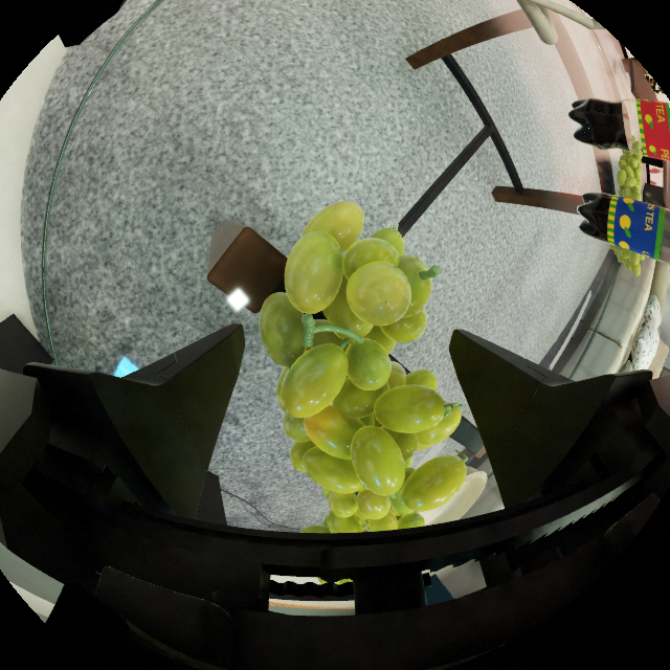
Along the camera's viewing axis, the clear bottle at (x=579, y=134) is 17 cm out.
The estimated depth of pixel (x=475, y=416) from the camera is 9 cm.
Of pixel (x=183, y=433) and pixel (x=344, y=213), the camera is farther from pixel (x=344, y=213).
